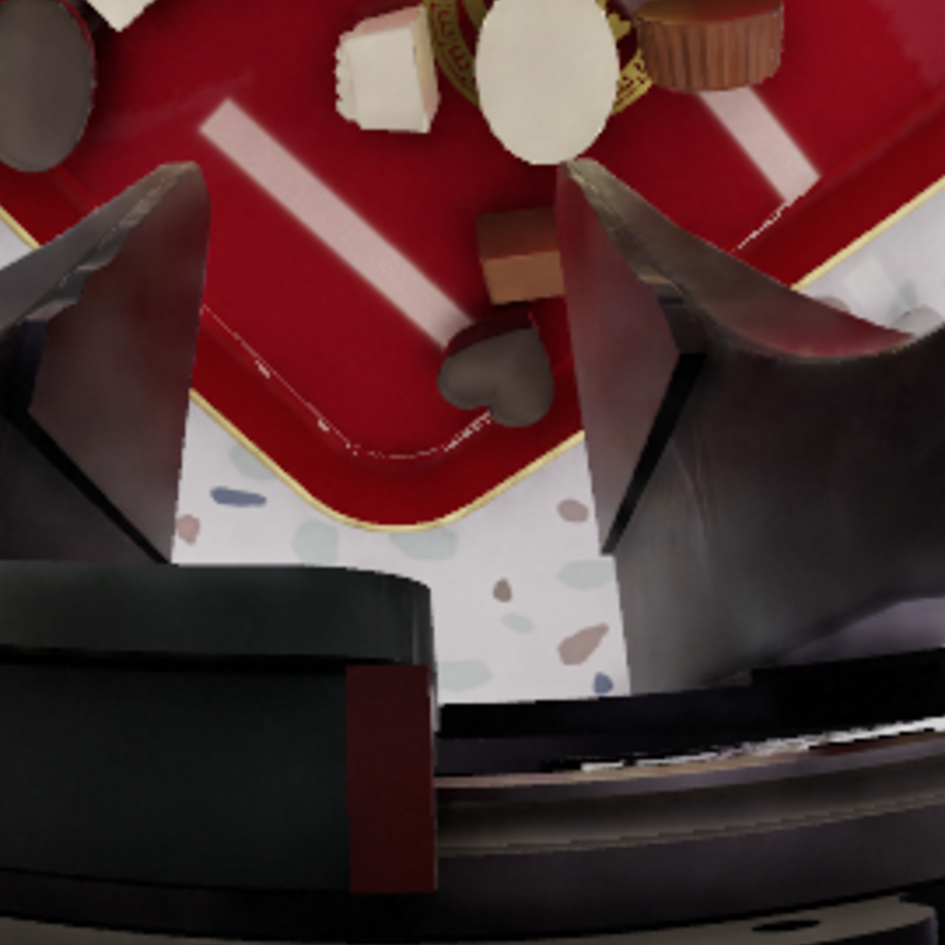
- breadth of the dark chocolate near [516, 369]: 27 mm.
- the dark chocolate near [516, 369] depth from viewpoint: 233 mm.
